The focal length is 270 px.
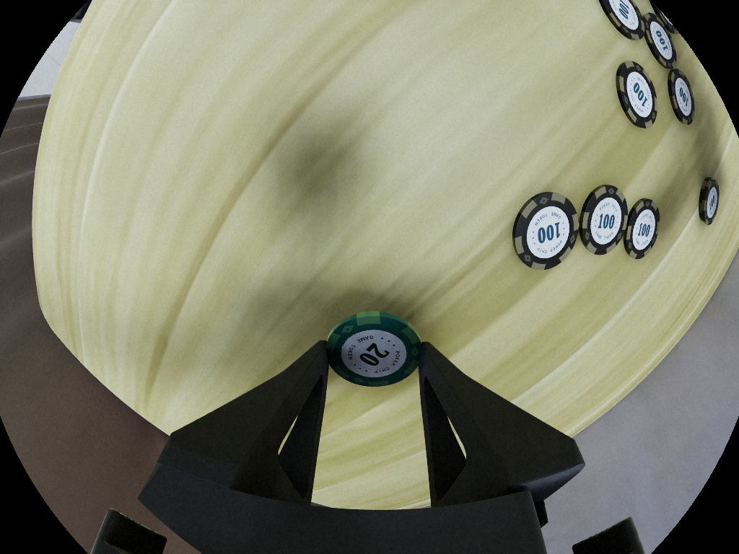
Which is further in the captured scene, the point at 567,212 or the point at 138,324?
the point at 138,324

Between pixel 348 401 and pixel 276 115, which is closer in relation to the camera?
pixel 276 115

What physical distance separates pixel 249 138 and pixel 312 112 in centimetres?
3.0

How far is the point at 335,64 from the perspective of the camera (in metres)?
0.085

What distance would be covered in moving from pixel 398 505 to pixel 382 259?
1.228 ft

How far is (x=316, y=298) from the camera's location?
134mm

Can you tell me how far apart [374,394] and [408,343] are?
80 millimetres

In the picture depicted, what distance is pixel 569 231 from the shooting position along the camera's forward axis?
0.362 ft

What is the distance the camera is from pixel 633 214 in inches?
4.03

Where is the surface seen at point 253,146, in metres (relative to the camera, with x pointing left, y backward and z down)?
(0.050, -0.101, -0.057)

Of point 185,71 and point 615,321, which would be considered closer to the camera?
point 185,71

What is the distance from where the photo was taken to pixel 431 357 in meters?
0.090

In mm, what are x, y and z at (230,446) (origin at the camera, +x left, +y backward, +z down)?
(26, -40, 32)

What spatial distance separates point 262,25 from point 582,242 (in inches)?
7.42

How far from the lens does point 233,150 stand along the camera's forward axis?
0.101 meters

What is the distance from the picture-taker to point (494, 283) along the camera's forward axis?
12.8 centimetres

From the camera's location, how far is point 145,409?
210mm
